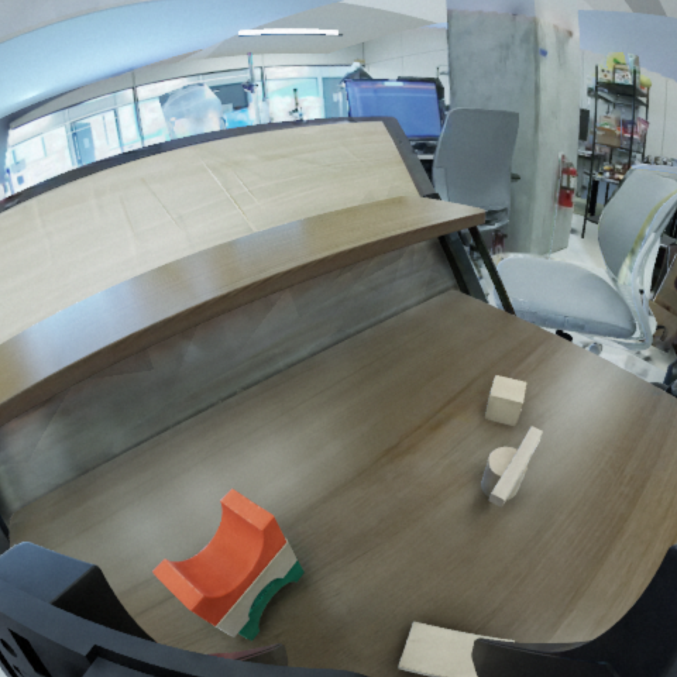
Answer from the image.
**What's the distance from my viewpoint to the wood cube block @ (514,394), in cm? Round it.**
28

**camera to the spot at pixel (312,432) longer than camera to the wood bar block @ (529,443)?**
yes

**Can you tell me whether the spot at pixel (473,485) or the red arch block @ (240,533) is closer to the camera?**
red arch block @ (240,533)

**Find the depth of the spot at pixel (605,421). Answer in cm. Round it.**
28

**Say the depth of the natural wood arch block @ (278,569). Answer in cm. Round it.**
17

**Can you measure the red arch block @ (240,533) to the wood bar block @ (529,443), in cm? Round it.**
19

